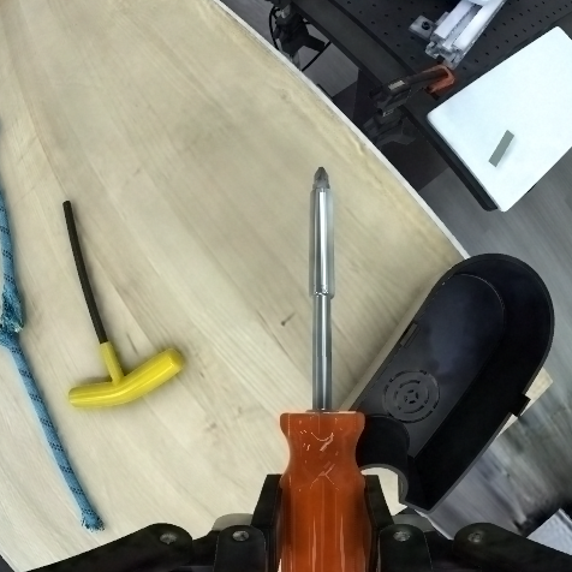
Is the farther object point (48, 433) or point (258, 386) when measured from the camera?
point (48, 433)

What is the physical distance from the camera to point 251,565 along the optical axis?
0.210 feet

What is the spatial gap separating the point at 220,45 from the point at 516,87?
0.381 metres

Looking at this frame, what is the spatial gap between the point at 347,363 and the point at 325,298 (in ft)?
0.464

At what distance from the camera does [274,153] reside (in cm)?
26.1

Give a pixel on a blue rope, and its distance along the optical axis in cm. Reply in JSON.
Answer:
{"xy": [57, 445], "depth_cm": 29.0}

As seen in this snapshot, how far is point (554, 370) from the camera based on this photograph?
3.272 feet

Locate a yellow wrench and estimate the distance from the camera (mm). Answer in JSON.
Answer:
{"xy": [127, 387], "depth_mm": 262}

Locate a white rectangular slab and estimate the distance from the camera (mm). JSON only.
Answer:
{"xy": [562, 93], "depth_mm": 332}

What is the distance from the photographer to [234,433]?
27.0 centimetres

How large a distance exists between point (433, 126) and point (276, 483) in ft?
1.325

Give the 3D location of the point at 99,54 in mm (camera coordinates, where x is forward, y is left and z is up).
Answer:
(286, 212, 240)

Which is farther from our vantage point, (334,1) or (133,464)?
(334,1)

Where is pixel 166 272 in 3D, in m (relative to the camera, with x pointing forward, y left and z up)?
(0.275, 0.097, 0.010)

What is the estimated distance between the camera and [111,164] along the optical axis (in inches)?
11.11

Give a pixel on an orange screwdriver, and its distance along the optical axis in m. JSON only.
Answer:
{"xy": [338, 549], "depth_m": 0.090}

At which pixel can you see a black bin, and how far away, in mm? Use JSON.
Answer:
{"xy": [493, 302], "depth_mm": 236}

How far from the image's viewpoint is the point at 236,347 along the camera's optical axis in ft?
0.879

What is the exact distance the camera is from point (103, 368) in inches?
11.28

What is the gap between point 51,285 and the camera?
0.294 m

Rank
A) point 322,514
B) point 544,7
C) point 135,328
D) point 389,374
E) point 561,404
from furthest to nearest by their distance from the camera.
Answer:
1. point 561,404
2. point 544,7
3. point 135,328
4. point 389,374
5. point 322,514

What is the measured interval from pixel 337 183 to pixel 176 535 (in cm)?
24.0
